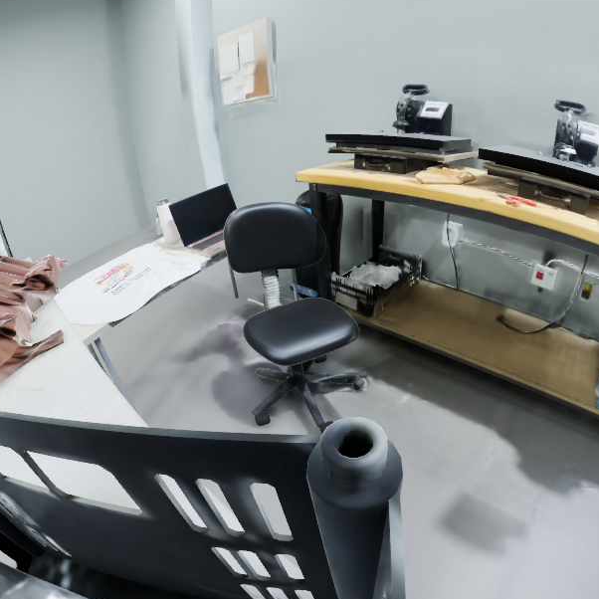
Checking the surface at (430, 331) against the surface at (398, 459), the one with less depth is the surface at (398, 459).
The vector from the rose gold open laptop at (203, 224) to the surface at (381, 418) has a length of 120 cm.
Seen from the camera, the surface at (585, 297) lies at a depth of 146 cm.
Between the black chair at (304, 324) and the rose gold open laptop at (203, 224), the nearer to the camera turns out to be the black chair.
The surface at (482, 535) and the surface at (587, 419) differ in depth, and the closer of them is the surface at (482, 535).
